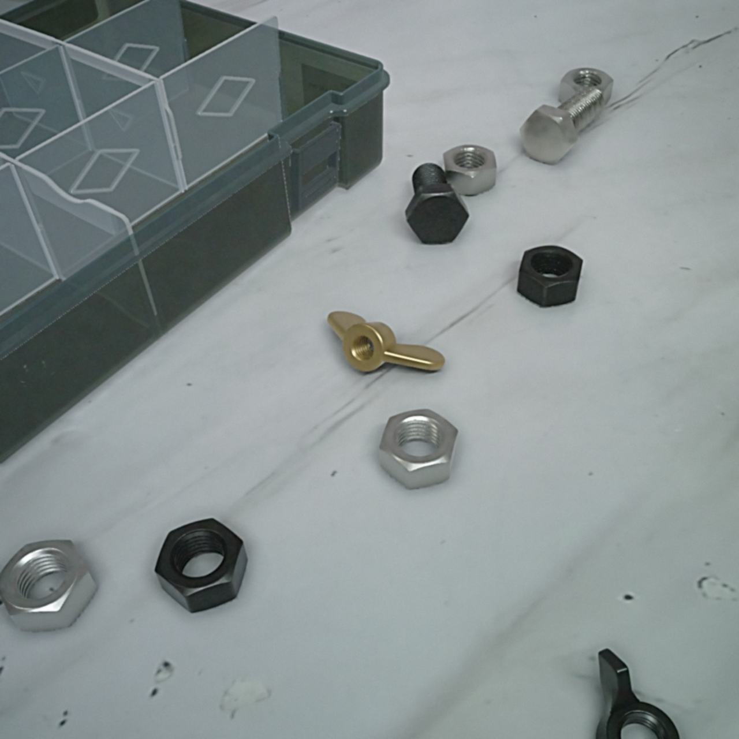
Q: The silver nut at [77, 586] is how far from the camera (inches)? Use a full sentence.
A: The silver nut at [77, 586] is at a depth of 9.6 inches.
Q: What's the depth of the black screw at [435, 223] in this frame (inches)? Use a full sentence.
A: The distance from the camera to the black screw at [435, 223] is 14.0 inches.
Q: is the point at [267, 359] closer than 5.2 inches to the camera
Return a boolean.
A: False
Q: Could you estimate how far the silver screw at [560, 131] is from the camera (inches)? Use a full sentence.
A: From the look of it, the silver screw at [560, 131] is 15.2 inches from the camera.
Q: How far away from the viewer does the point at [235, 362] sit (inches)? Use a full sentence.
A: From the viewpoint of this photo, the point at [235, 362] is 12.6 inches away.
Q: Need to know the nearer one: the point at [517, 725] or the brass nut at [351, 335]. Use a full sentence.
A: Out of the point at [517, 725] and the brass nut at [351, 335], closest to the camera is the point at [517, 725].
Q: Work out how far the black hex nut at [551, 259] is from the camera's viewpoint. [inches] Use a full sentence.
A: In camera coordinates, the black hex nut at [551, 259] has a depth of 13.4 inches.
Q: What depth would a depth sensor at the camera report for the black fastener at [611, 680] (inches)? Use a full sentence.
A: The picture puts the black fastener at [611, 680] at a depth of 8.5 inches.
